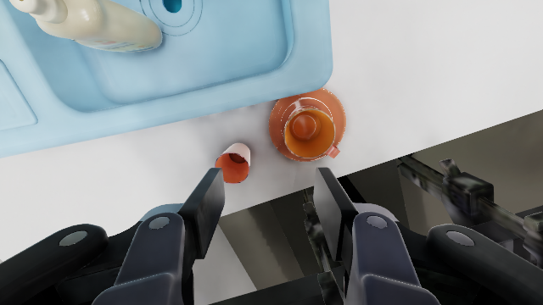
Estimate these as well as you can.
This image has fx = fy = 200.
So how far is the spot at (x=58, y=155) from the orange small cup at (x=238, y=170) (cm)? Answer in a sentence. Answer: The distance of the spot at (x=58, y=155) from the orange small cup at (x=238, y=170) is about 26.3 centimeters.
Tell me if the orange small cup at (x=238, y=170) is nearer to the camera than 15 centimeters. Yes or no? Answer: No
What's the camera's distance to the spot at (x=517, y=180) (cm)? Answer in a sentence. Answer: Looking through the camera, the spot at (x=517, y=180) is about 100.9 centimeters away.
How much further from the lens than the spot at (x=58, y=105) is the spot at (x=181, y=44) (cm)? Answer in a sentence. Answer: The spot at (x=181, y=44) sits deeper in the scene than the spot at (x=58, y=105), by 3.6 centimeters.
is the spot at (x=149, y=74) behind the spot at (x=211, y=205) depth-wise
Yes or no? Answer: Yes
